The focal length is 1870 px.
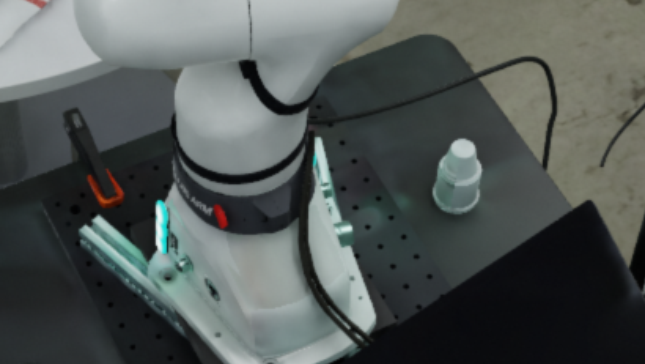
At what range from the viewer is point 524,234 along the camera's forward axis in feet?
5.918

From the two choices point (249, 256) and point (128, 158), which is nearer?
point (249, 256)

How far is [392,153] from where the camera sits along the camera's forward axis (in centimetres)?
185.9

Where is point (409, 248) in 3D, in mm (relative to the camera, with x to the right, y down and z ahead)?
(83, 63, 1773)

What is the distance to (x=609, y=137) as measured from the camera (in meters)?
2.902

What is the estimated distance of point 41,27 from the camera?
2.028 m

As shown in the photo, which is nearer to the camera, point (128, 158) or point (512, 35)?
point (128, 158)

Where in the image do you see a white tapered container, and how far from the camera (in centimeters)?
[450, 191], 179.1 centimeters

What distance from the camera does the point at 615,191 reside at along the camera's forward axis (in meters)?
2.839

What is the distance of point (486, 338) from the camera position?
141.6cm

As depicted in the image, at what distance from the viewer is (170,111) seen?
9.454 ft

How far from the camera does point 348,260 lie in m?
1.705

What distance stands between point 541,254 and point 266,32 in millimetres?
269

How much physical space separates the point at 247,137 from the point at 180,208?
5.56 inches

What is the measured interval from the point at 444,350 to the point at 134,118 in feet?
4.928

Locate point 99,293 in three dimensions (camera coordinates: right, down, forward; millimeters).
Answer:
(-205, 103, 1730)

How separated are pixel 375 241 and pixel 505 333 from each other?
382 millimetres

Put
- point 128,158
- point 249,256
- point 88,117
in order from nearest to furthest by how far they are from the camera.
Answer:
point 249,256 → point 128,158 → point 88,117
